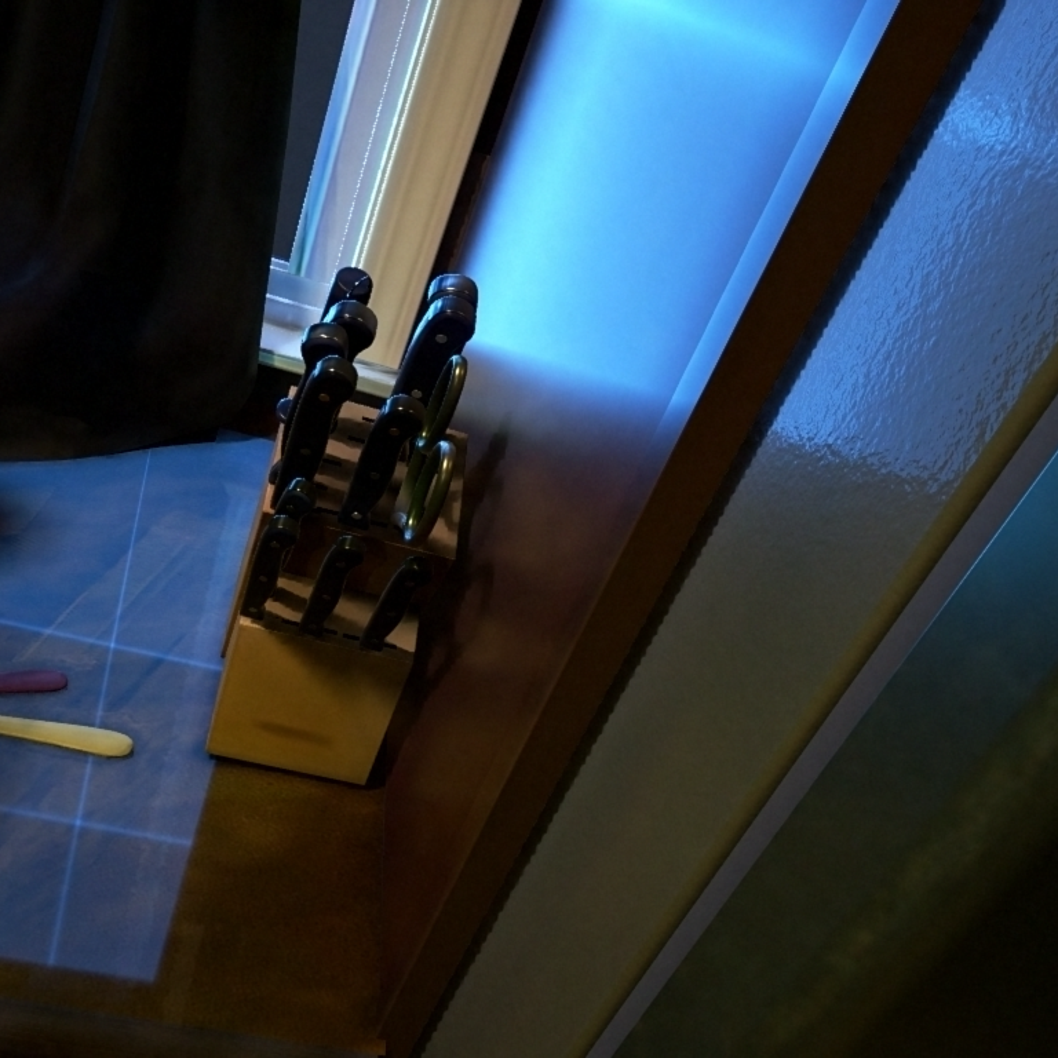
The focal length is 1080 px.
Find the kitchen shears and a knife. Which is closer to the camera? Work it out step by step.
Kitchen shears: at (445, 455), depth ~ 49.4 cm
Knife: at (398, 601), depth ~ 56.9 cm
Compare the depths: 49.4 < 56.9
Answer: kitchen shears
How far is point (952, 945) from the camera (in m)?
0.244
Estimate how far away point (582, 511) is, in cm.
44.5
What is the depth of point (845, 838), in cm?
26.8
